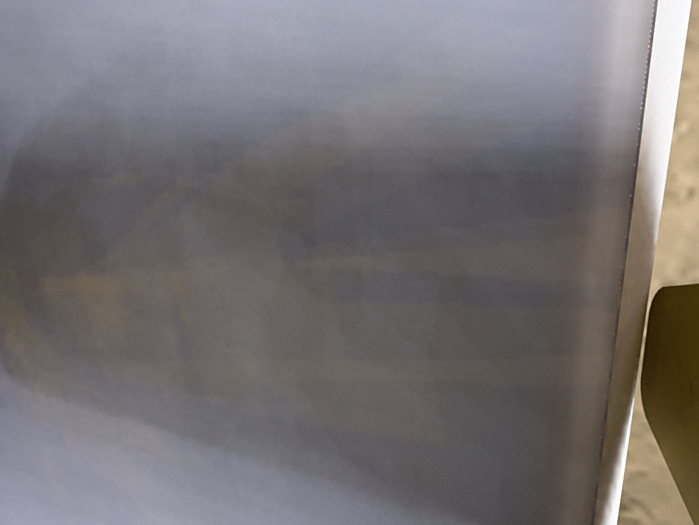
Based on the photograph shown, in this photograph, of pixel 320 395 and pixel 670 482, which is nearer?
pixel 320 395

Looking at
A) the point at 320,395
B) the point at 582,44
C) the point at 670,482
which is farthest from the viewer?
the point at 670,482

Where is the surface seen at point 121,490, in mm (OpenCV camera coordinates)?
(-27, 27, 94)

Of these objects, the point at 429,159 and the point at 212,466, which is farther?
the point at 212,466

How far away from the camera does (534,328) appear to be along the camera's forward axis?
0.216ft

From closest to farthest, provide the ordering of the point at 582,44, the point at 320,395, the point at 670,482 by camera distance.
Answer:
the point at 582,44, the point at 320,395, the point at 670,482

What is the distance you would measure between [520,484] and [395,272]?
2.3 centimetres

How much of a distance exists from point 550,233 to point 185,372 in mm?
41

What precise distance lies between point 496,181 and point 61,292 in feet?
0.16

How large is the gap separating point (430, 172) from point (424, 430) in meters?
0.03

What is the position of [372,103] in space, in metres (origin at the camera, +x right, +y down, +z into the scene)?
(0.002, -0.013, 0.063)

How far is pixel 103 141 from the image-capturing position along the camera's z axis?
0.244ft

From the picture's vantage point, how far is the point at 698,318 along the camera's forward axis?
0.259ft

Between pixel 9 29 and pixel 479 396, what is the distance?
0.06 metres

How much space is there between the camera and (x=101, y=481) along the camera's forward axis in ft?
0.31

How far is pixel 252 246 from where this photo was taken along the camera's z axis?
73 mm

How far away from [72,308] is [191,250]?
0.02 metres

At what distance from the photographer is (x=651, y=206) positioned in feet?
0.24

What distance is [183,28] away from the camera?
6.6 cm

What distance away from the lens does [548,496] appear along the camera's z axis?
7.2 centimetres

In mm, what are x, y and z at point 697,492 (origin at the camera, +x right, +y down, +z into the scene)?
(35, 23, 80)

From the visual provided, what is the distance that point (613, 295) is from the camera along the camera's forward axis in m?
0.06

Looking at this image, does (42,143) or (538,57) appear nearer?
(538,57)
